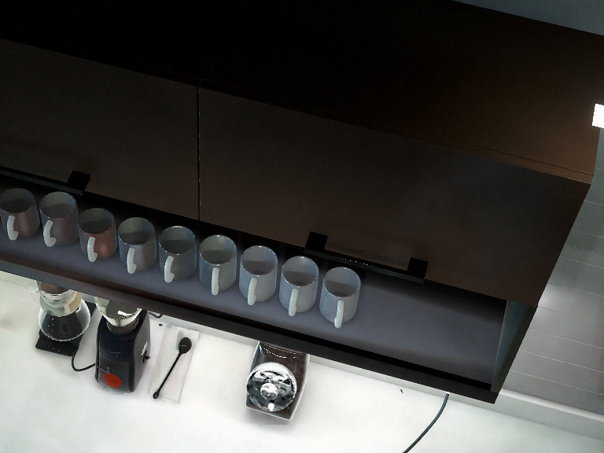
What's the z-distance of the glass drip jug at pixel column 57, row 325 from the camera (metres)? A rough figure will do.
3.0 m
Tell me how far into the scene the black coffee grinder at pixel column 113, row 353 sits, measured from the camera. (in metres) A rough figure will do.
2.9 m
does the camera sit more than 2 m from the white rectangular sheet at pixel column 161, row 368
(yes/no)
yes
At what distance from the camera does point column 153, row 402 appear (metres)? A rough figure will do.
3.0 m
